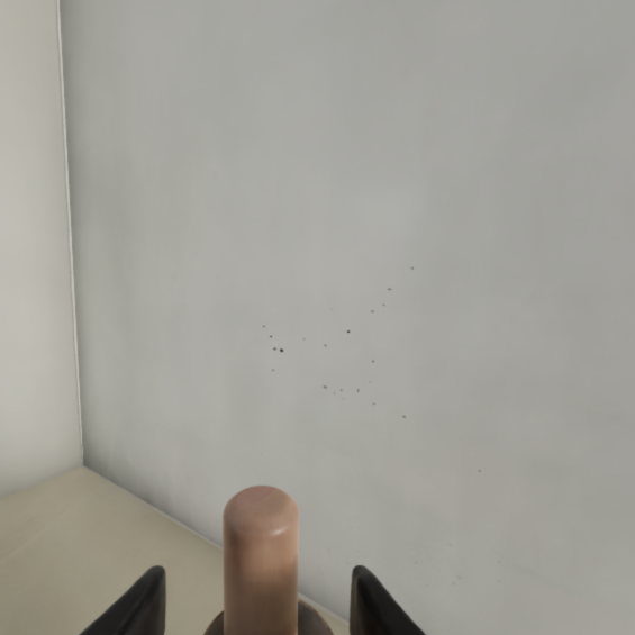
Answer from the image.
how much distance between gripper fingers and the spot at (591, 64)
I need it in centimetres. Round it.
39 centimetres
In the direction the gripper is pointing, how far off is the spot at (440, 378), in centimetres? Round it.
22 centimetres
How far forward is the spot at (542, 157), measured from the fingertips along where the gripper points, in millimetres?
163 millimetres
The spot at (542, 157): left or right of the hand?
right
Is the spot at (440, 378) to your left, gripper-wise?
nope
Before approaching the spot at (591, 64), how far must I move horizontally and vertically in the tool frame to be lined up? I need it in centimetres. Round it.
right: 24 centimetres; up: 28 centimetres
